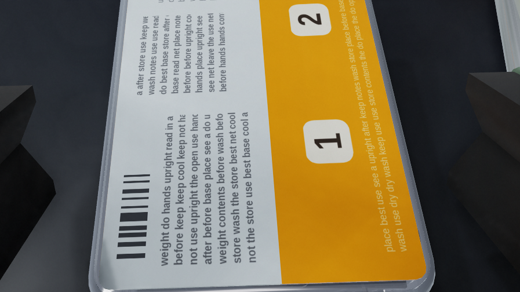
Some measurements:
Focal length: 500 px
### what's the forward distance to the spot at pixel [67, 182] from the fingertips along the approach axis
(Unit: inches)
0.4 inches

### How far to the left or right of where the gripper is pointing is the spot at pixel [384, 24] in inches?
right by 1.6 inches

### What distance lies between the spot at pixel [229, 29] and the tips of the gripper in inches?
0.7 inches

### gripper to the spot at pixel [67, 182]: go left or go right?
left

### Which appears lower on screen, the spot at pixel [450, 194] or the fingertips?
the spot at pixel [450, 194]

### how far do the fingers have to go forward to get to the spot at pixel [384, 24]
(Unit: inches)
2.1 inches

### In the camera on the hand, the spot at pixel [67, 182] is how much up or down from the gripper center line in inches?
down by 0.9 inches

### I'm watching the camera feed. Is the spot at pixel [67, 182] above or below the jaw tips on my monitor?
below

